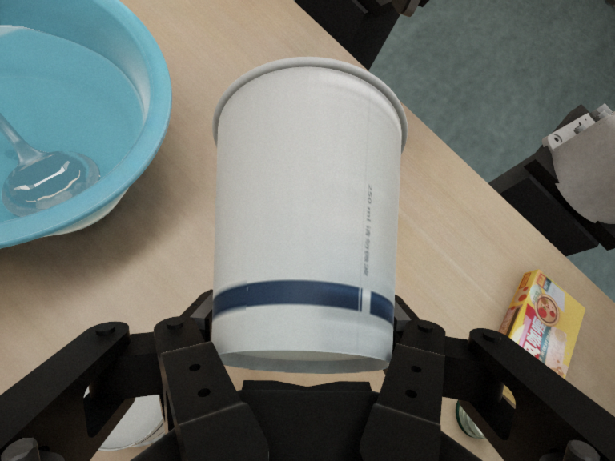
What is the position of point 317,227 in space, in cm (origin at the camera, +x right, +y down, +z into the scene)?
(0.3, -0.1, 9.0)

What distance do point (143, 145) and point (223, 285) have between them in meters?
0.197

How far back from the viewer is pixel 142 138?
25.0 cm

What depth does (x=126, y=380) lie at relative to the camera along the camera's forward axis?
9.7 centimetres

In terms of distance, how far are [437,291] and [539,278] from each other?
0.431ft

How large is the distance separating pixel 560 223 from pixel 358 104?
0.548m

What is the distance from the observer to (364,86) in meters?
0.113

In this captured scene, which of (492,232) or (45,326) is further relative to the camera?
(492,232)

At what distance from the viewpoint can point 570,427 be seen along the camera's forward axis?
0.231ft

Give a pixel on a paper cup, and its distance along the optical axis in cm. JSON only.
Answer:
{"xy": [311, 190], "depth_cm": 9.4}

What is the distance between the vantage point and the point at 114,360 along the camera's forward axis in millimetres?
95

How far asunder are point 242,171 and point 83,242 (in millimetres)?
269

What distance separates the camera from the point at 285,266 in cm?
8.6

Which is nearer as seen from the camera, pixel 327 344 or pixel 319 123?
pixel 327 344

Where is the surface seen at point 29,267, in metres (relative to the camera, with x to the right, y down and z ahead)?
(-0.232, 0.031, 0.283)

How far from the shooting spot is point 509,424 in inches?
3.75

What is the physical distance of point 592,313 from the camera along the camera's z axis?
0.442 m

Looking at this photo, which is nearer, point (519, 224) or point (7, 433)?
point (7, 433)
